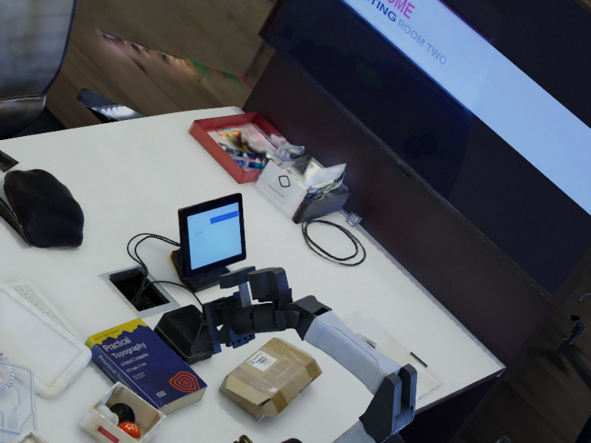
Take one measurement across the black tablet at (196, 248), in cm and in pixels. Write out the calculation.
Physical span: about 21.1 cm
Opposite edges: (168, 256), (244, 235)
Span in pixels = sqrt((244 - 168)^2 + (256 - 235)^2) = 79 px
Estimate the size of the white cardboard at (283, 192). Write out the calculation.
Physical span: about 15.2 cm
Opposite edges: (261, 173), (299, 206)
Span in pixels = sqrt((299 - 261)^2 + (206 - 173)^2) = 50 px
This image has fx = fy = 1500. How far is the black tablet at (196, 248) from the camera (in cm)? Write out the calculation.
Distance = focal length * physical span / span in pixels = 1500 * 21.1 / 79 = 400.6 cm
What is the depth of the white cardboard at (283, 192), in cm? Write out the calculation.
Distance = focal length * physical span / span in pixels = 1500 * 15.2 / 50 = 456.0 cm
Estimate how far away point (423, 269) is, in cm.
442.0
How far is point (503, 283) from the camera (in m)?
4.267
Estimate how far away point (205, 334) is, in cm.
293.4
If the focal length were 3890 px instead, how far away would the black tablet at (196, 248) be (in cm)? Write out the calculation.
Distance = focal length * physical span / span in pixels = 3890 * 21.1 / 79 = 1039.0 cm
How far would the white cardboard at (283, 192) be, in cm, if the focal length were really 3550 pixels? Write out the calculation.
Distance = focal length * physical span / span in pixels = 3550 * 15.2 / 50 = 1079.2 cm
